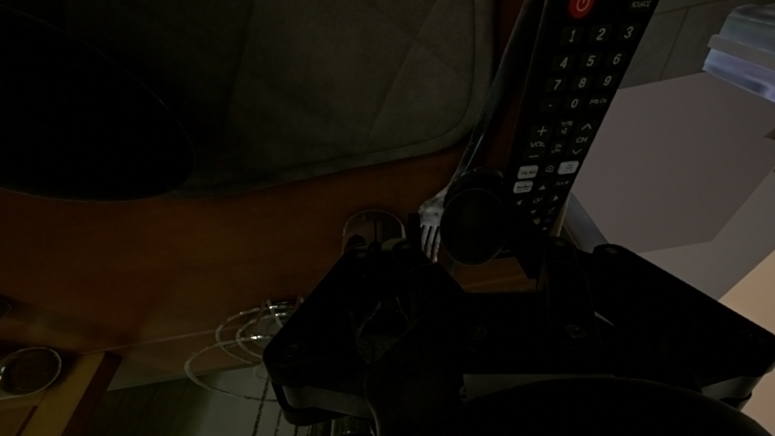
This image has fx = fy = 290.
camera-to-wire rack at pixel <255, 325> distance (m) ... 0.216
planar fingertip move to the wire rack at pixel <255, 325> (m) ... 0.148 to the left, 0.083 down
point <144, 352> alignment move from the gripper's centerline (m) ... 0.326 to the left, 0.185 down
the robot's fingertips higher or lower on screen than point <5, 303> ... higher
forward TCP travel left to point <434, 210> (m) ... 0.031
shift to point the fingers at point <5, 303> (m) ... 0.358 to the left, 0.081 down
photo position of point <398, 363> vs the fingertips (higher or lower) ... lower
